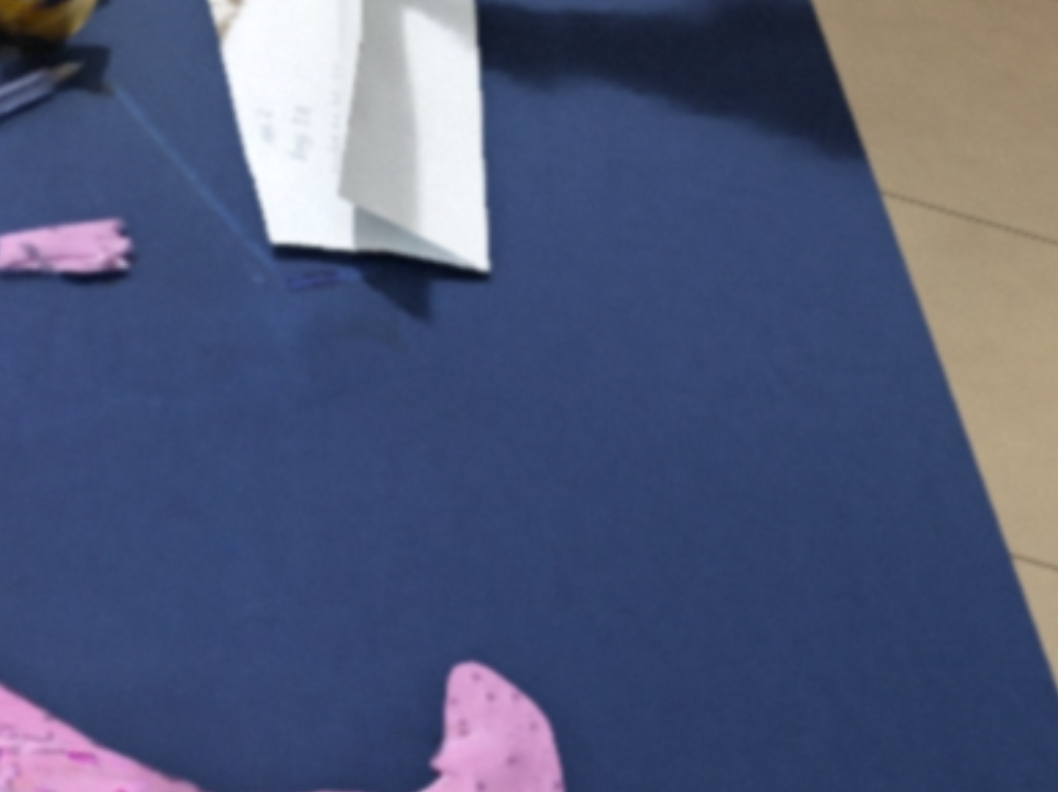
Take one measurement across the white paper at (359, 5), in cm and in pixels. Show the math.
Real size ≈ 9.1 cm
Edges: (211, 13), (473, 0)
Size in the image = √((473 − 211)² + (13 − 0)²) = 262 px
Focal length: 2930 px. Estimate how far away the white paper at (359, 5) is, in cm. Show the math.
Depth = focal length × real size / size in the image = 2930 × 9.1 / 262 = 101.8 cm
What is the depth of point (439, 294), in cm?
86.0
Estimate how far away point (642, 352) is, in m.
0.861
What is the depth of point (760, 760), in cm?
73.8
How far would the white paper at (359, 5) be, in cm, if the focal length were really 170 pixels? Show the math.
Depth = focal length × real size / size in the image = 170 × 9.1 / 262 = 5.9 cm
